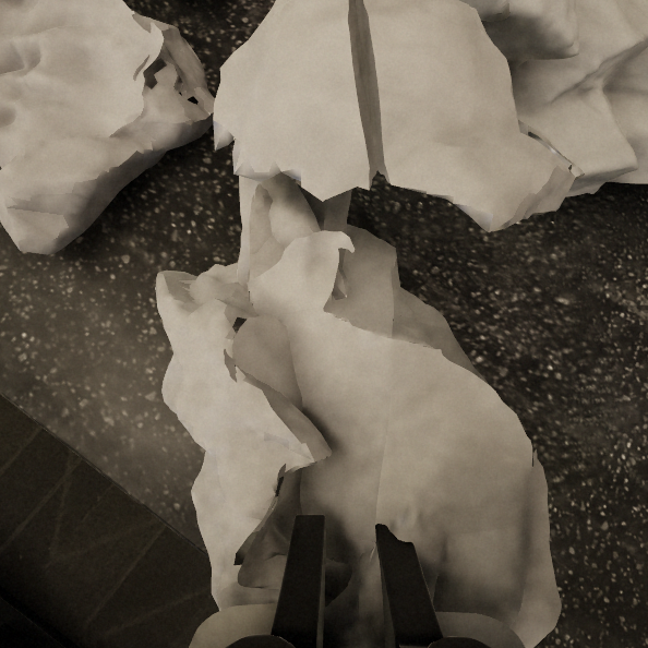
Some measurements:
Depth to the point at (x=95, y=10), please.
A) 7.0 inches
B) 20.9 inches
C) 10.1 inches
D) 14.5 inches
A

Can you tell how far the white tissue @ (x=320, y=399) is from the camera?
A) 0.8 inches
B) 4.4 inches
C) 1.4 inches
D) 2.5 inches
B

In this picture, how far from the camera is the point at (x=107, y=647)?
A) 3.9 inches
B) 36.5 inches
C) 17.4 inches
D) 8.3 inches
B

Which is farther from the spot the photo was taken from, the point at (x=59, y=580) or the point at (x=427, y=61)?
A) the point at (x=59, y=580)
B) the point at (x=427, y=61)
A

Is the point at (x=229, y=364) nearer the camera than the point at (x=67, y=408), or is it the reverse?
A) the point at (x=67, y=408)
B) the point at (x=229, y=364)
B

